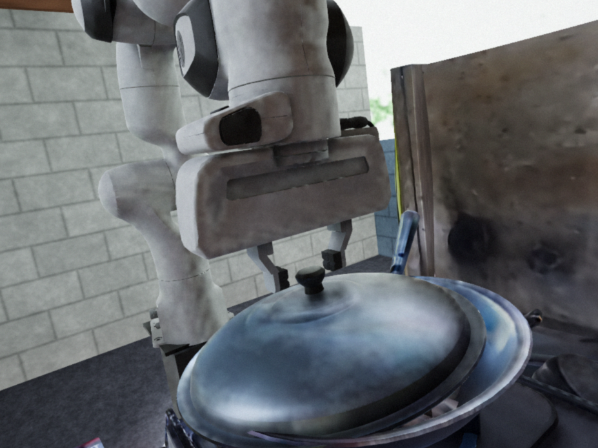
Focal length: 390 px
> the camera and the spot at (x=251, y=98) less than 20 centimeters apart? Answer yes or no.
No
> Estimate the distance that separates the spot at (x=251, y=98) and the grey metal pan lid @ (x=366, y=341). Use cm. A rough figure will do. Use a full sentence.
The estimated distance from the grey metal pan lid @ (x=366, y=341) to the spot at (x=251, y=98) is 19 centimeters.
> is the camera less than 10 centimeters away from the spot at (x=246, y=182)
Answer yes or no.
No
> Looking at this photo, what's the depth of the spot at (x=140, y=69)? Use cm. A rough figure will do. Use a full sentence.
Looking through the camera, the spot at (x=140, y=69) is about 71 centimeters away.
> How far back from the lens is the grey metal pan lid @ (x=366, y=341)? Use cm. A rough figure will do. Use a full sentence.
The camera sees the grey metal pan lid @ (x=366, y=341) at a depth of 27 centimeters.
